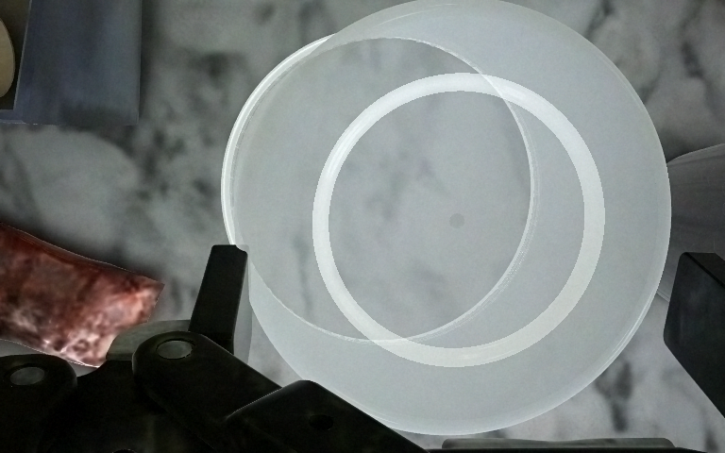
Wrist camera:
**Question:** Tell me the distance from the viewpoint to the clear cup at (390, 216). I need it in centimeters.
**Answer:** It's roughly 15.3 centimeters from the lens.

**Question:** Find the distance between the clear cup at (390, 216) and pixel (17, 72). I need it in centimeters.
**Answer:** 17.8 centimeters or so.

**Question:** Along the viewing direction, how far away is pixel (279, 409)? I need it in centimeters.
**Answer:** Approximately 9.0 centimeters.

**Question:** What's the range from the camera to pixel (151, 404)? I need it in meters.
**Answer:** It's 0.107 meters away.

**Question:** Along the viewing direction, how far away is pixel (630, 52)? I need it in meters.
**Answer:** It's roughly 0.293 meters from the lens.

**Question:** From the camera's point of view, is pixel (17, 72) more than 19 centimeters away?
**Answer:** Yes

